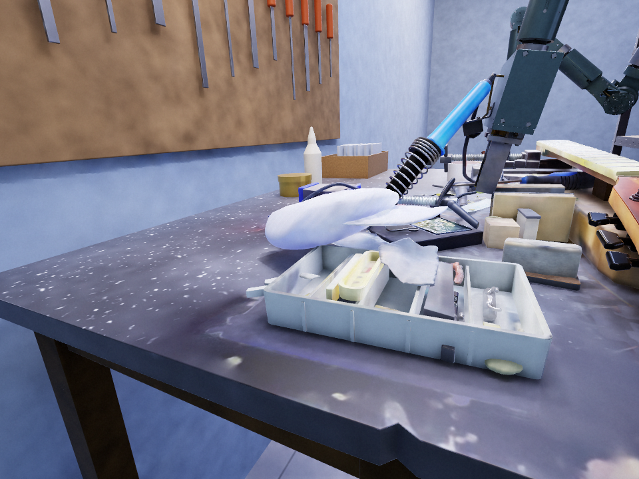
the pale yellow oval case at [359, 281] z distance from camera - 265 mm
more remote of the glue bottle at [315, 159] and the blue soldering iron at [472, 96] - the glue bottle
point [39, 96]/the white plastic bag at [329, 226] farther from lens - point [39, 96]
distance camera to point [277, 229] - 360 mm
3D distance between the glue bottle at [315, 159] and the white plastic bag at [329, 226] - 628 mm
point [46, 400] depth (from camera) - 482 mm
point [325, 78] or point [200, 107] in front - point [200, 107]
